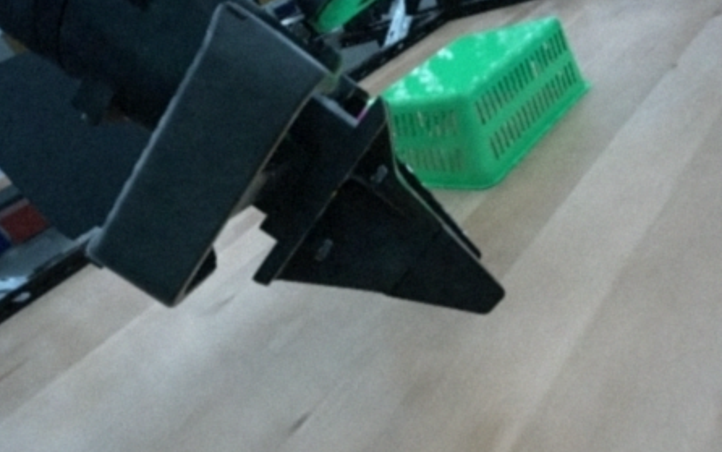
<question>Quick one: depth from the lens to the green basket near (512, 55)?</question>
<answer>30.6 cm</answer>
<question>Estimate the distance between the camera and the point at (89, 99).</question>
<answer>14.3 cm</answer>
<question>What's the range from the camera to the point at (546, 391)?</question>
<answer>16.2 cm</answer>
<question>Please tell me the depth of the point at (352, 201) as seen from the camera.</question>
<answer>13.8 cm</answer>
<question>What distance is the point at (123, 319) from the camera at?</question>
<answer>34.2 cm</answer>
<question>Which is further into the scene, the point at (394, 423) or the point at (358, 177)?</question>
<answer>The point at (394, 423)</answer>
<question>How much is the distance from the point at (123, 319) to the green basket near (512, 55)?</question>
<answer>33.3 cm</answer>
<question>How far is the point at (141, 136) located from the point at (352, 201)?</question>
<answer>154.9 cm</answer>
